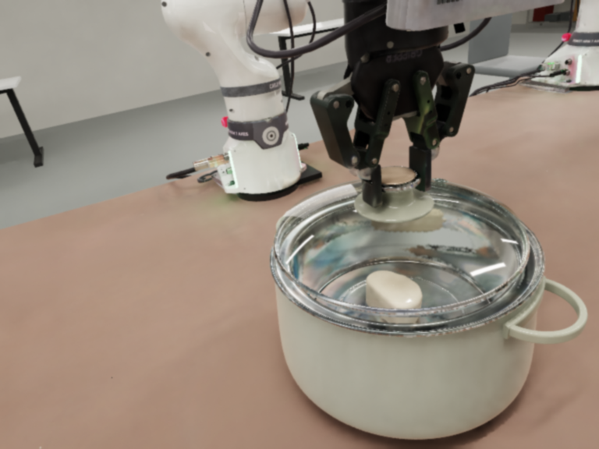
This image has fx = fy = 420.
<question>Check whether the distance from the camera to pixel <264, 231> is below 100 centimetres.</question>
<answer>Yes.</answer>
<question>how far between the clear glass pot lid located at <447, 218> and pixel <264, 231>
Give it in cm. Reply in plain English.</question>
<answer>They're about 42.2 centimetres apart.</answer>
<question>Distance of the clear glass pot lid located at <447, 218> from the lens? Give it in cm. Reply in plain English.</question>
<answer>35.2 centimetres.</answer>
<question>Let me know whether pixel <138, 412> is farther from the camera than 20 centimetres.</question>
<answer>Yes.</answer>
